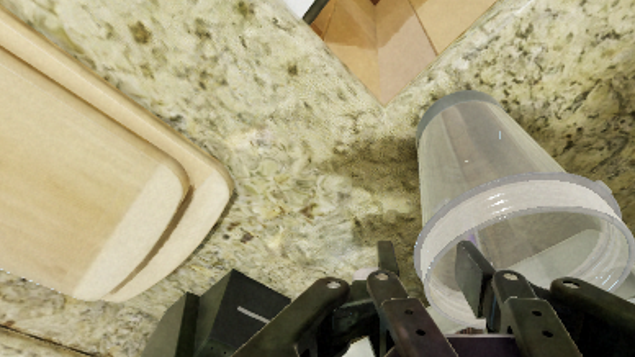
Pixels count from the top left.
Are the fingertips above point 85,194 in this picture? no
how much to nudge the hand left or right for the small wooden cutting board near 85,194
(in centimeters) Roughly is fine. 29 to the left
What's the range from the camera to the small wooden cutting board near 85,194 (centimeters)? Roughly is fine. 30
